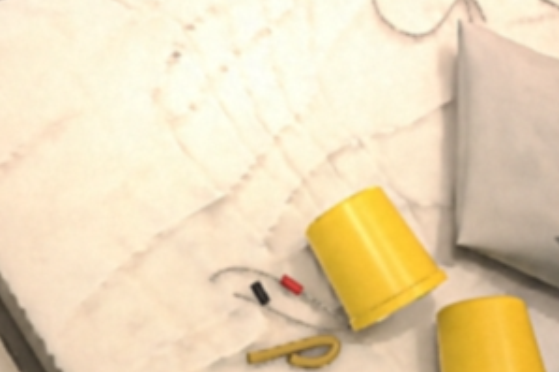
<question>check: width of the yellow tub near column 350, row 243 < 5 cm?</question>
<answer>no</answer>
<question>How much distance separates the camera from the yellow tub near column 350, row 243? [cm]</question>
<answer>71.5 cm</answer>
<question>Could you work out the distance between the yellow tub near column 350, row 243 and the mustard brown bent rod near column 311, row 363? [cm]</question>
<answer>15.5 cm</answer>
